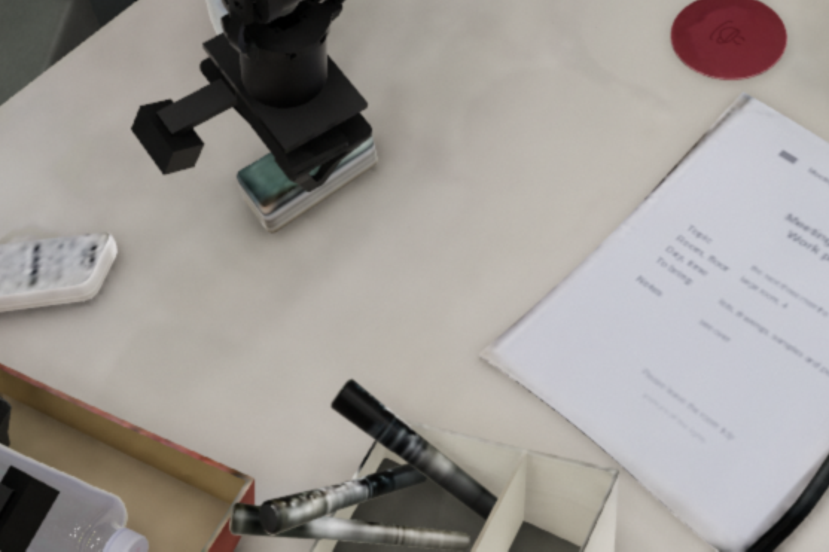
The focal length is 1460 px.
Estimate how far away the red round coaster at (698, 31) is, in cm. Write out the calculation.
Real size ≈ 9.1 cm
Edge pixels: (670, 37), (786, 37)
Size in pixels = 786 − 670 = 116 px
Depth = focal length × real size ÷ size in pixels = 1460 × 9.1 ÷ 116 = 114.5 cm
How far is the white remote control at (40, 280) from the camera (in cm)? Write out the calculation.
Real size ≈ 5.0 cm
Edge pixels: (36, 239), (44, 306)
Size in pixels = √((44 − 36)² + (306 − 239)²) = 67 px
Depth = focal length × real size ÷ size in pixels = 1460 × 5.0 ÷ 67 = 109.0 cm
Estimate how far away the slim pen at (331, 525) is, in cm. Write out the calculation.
Real size ≈ 14.3 cm
Edge pixels: (230, 518), (468, 536)
Size in pixels = √((468 − 230)² + (536 − 518)²) = 239 px
Depth = focal length × real size ÷ size in pixels = 1460 × 14.3 ÷ 239 = 87.4 cm
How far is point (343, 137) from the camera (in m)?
0.978
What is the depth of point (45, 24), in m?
1.673
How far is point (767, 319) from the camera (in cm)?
99.1
